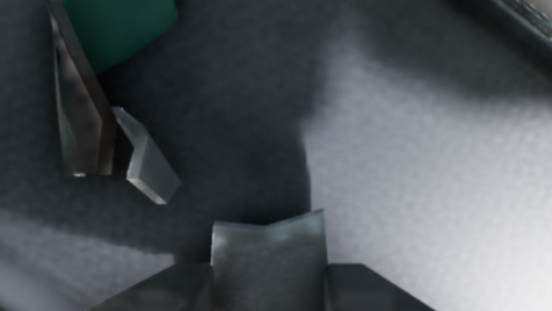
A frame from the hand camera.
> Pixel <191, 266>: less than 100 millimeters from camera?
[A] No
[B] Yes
B
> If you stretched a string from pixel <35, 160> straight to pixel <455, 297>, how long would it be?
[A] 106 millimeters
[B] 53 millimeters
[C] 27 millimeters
B
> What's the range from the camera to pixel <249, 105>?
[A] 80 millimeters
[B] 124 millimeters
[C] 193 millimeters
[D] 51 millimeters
A
